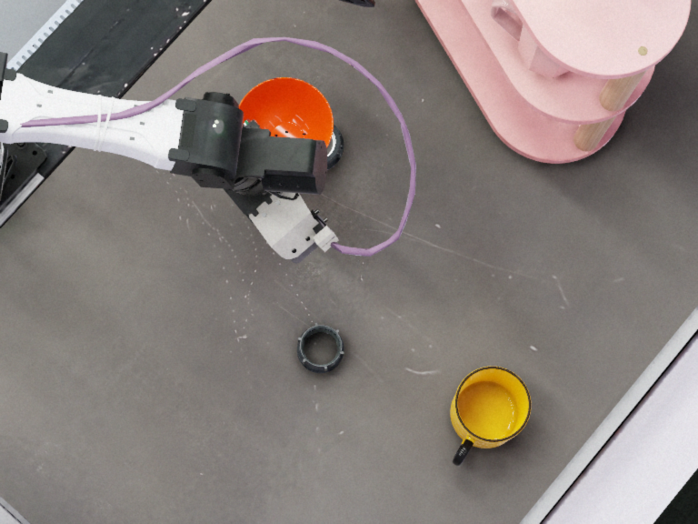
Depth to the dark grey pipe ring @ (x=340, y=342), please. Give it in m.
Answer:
2.19
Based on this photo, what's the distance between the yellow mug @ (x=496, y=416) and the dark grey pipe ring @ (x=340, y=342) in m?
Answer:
0.21
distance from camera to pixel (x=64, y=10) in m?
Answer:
2.29
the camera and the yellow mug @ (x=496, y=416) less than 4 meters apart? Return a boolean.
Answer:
true
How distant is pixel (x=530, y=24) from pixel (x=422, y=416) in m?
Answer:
0.52
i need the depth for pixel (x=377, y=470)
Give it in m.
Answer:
2.19
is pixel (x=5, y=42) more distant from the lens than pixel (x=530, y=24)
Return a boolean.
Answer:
true
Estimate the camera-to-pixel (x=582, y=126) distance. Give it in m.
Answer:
2.21
